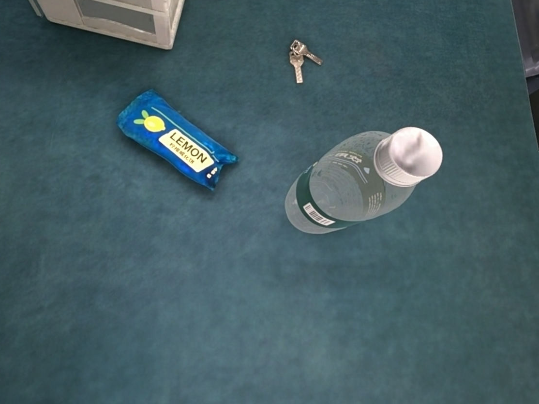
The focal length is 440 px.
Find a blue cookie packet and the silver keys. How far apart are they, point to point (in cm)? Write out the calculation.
Blue cookie packet: at (170, 136), depth ≈ 45.5 cm
Silver keys: at (302, 48), depth ≈ 53.2 cm
Difference across the image ≈ 18.7 cm
Depth difference = 53.2 − 45.5 = 7.7 cm
Total distance = √(difference across the image² + depth difference²) = √(18.7² + 7.7²) = 20.2 cm
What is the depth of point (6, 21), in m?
0.508
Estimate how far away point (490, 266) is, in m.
0.477
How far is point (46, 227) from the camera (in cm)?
44.2
